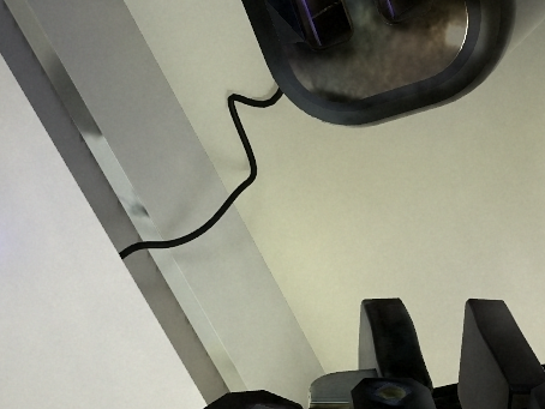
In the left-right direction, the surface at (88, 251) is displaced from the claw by 7.8 centimetres left.
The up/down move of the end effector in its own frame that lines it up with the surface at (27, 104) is 3.4 centimetres up.
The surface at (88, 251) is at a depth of 22.7 centimetres.
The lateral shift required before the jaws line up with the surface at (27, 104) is 9.3 centimetres left.
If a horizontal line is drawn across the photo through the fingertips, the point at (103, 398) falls below it.
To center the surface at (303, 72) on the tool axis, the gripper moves 1.6 centimetres left and 0.1 centimetres up.
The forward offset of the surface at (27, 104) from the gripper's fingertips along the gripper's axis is 6.7 centimetres.
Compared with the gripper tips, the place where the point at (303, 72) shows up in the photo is higher.
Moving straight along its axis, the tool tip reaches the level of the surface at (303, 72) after 35.5 centimetres.
